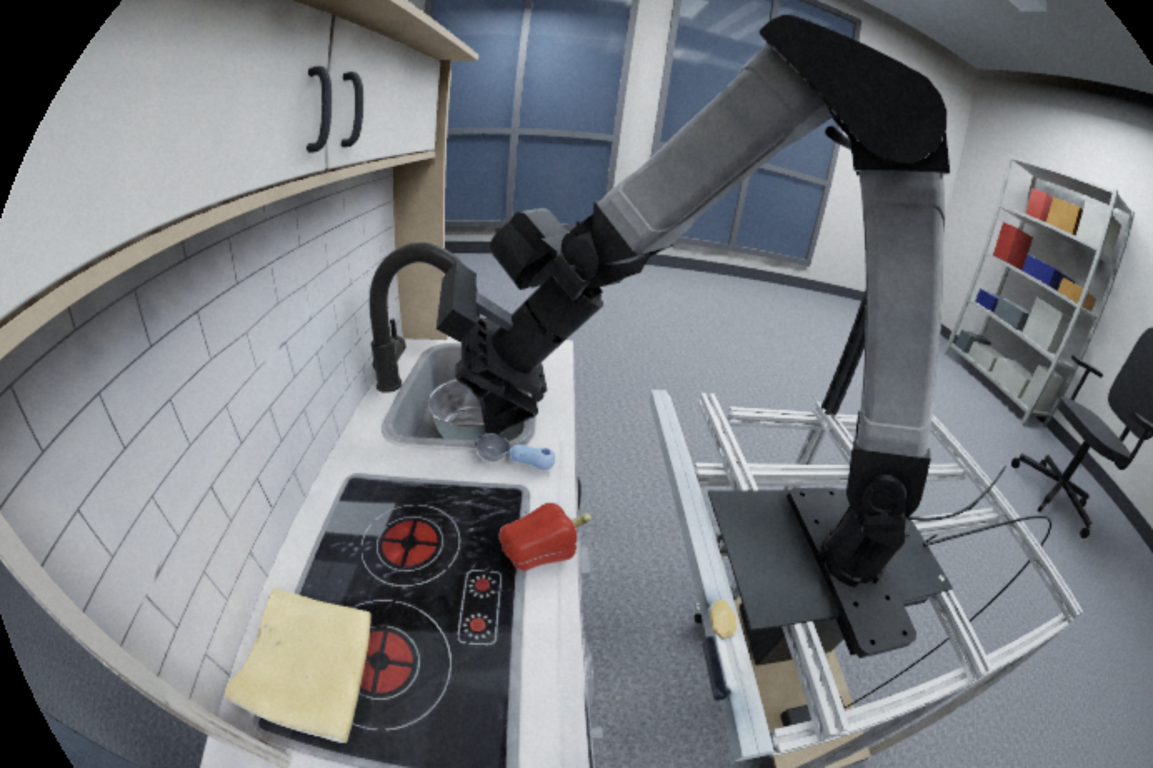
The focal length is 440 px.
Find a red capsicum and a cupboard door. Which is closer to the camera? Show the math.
Red capsicum: pixel (535, 537), depth ≈ 32.8 cm
Cupboard door: pixel (382, 67), depth ≈ 27.9 cm
Compare the depths: 27.9 < 32.8
Closer to the camera: cupboard door
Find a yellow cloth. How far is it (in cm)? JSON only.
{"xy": [309, 685], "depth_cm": 21.6}
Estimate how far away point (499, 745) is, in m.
0.224
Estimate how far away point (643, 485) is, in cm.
137.5
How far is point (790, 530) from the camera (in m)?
0.411
